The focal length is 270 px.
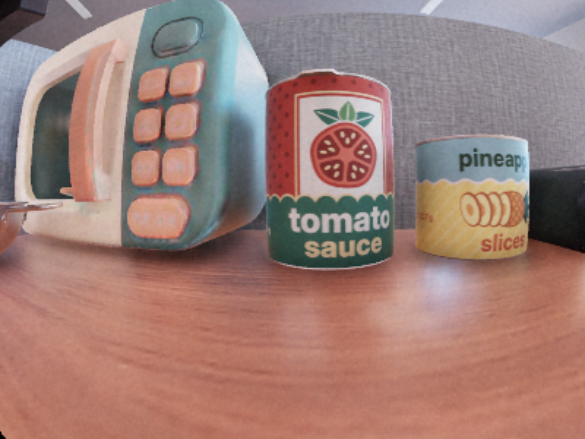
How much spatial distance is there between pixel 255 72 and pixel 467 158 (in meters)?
0.142

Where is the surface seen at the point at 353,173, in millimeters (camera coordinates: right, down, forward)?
(24, -18, 105)

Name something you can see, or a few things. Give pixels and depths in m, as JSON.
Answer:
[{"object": "tomato sauce can", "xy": [335, 208], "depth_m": 0.106}, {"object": "silver metal pot", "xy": [13, 217], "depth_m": 0.093}]

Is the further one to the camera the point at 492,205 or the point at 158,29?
the point at 158,29

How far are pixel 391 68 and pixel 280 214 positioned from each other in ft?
0.574

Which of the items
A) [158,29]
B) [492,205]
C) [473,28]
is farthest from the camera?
[473,28]

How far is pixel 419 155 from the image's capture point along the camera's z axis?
12.6 centimetres

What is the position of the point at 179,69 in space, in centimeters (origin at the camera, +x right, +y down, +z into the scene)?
(-6.1, -7.5, 11.9)

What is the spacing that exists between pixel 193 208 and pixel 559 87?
349mm

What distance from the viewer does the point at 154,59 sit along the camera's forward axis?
0.123m

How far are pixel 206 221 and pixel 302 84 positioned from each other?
0.249 ft

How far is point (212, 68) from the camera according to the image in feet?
0.394

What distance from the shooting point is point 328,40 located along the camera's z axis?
206 millimetres

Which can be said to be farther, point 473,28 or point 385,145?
point 473,28

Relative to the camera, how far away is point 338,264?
109mm

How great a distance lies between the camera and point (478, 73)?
0.600ft

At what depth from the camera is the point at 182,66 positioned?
0.389ft

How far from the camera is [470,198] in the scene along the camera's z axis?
0.101 m
